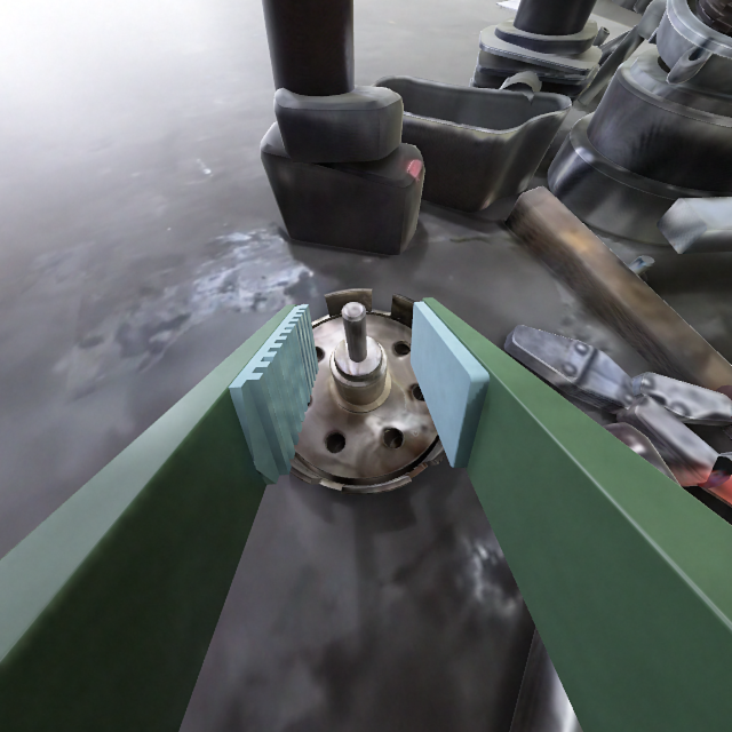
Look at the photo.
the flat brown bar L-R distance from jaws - Right by 7.6 inches.
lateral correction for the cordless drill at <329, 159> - Left.
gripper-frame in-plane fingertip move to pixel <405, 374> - Right by 1.1 inches; down by 2.0 inches.
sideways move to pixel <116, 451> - Left by 6.3 inches.
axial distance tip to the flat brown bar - 4.1 inches.
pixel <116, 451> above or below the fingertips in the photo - Below.
